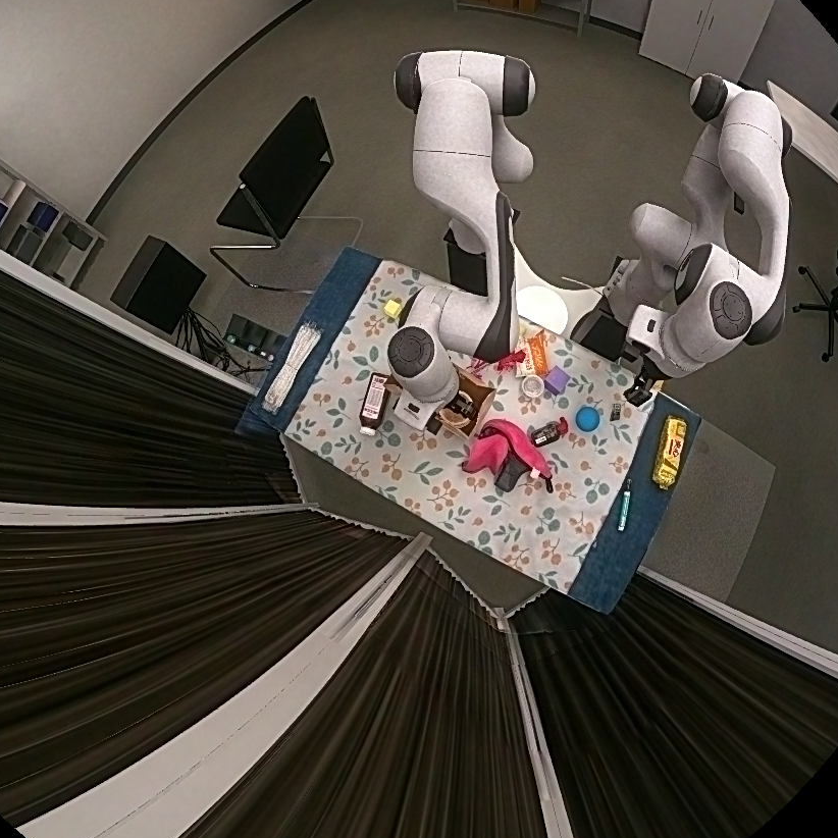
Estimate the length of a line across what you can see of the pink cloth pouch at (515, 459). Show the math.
Actual size ≈ 14.3 cm
Edges: (501, 489), (527, 437)
Apparent size = √((527 - 501)² + (489 - 437)²) = 58 px
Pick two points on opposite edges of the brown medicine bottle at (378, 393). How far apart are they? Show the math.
Actual size ≈ 14.5 cm
Edges: (368, 427), (384, 374)
Apparent size = √((384 - 368)² + (427 - 374)²) = 55 px
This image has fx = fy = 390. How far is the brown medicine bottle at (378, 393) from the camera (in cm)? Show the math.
Depth = focal length × actual size / apparent size = 390 × 14.5 / 55 = 102.8 cm
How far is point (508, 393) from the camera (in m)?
0.99
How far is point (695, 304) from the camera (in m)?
0.37
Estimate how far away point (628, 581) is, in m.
0.82
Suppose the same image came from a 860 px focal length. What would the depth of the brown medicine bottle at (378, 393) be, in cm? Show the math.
Depth = focal length × actual size / apparent size = 860 × 14.5 / 55 = 226.7 cm
